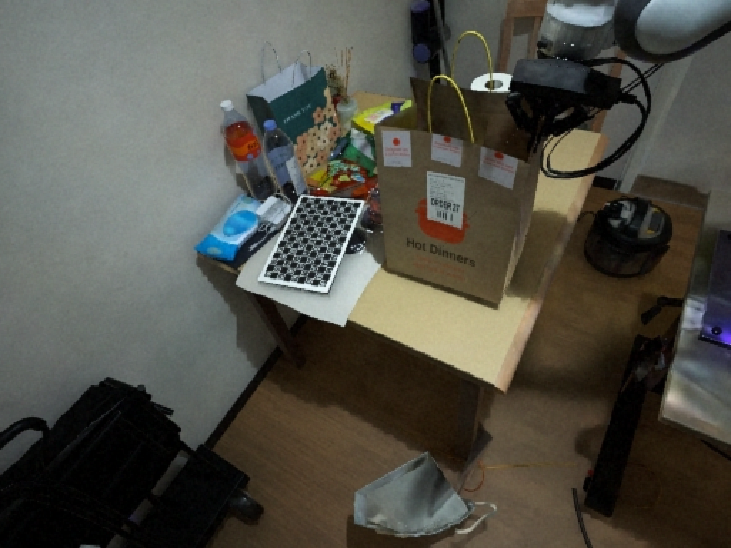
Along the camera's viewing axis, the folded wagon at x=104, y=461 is 98 cm out.
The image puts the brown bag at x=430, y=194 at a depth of 84 cm.
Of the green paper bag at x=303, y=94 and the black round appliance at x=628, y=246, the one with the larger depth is the black round appliance.
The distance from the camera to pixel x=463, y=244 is 88 cm.
